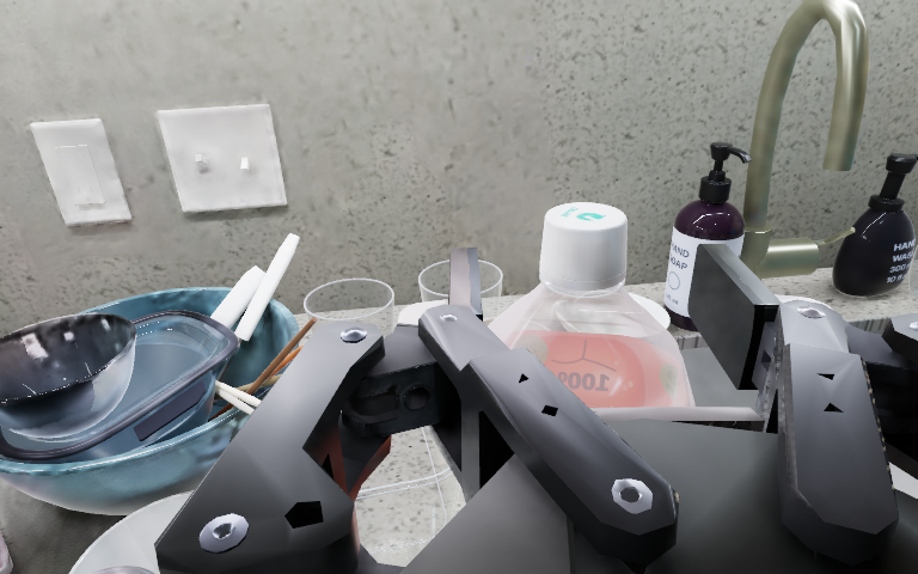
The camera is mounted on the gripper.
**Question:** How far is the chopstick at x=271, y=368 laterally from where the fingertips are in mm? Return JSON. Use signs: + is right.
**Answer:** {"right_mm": -171}

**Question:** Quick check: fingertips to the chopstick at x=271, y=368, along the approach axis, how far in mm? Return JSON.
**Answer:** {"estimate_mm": 211}

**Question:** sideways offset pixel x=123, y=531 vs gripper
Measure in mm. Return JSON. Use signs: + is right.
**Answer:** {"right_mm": -265}

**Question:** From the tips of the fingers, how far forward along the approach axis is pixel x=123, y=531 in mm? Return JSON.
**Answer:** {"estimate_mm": 143}

